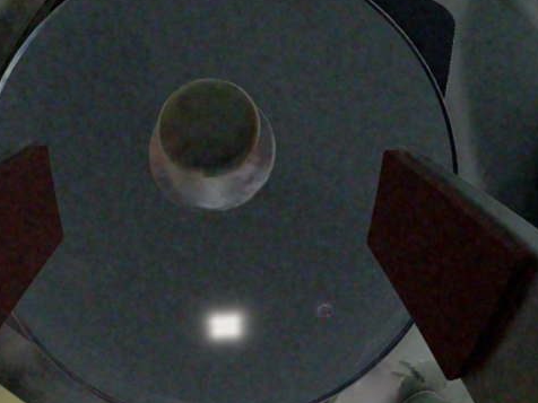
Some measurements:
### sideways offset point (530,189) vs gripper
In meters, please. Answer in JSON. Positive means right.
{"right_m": 0.259}

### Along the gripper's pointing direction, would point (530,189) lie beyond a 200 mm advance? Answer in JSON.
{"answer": false}

